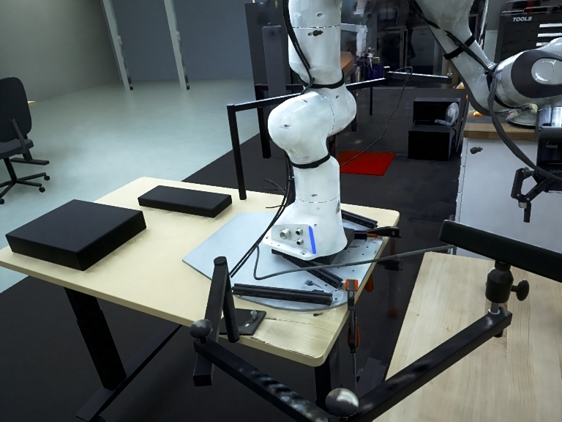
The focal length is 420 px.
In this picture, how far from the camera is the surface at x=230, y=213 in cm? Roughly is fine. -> It's roughly 143 cm from the lens.
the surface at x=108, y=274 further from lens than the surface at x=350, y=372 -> No
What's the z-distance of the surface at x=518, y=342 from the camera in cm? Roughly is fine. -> Around 82 cm.
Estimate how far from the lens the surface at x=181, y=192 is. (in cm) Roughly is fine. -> It's 153 cm away.
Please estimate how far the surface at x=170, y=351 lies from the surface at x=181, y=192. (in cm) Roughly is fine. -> Around 98 cm.
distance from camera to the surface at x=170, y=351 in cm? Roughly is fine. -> 211 cm from the camera.
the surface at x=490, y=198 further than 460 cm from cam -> No
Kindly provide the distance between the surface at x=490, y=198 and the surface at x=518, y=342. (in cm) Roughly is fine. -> Somewhere around 146 cm.
